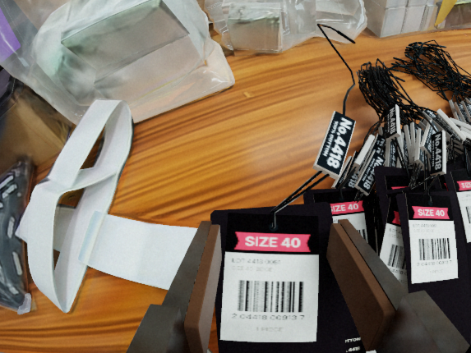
(1) In the robot's wrist image, does the tool tip move up or down to aim at the white strap at (105,241)?
Solution: down
(2) How much does the wrist need to advance for the fingertips to be even with the white strap at (105,241)? I need it in m.
Solution: roughly 0.081 m
(3) Looking down from my wrist, is the white strap at (105,241) off to my left?
Solution: yes
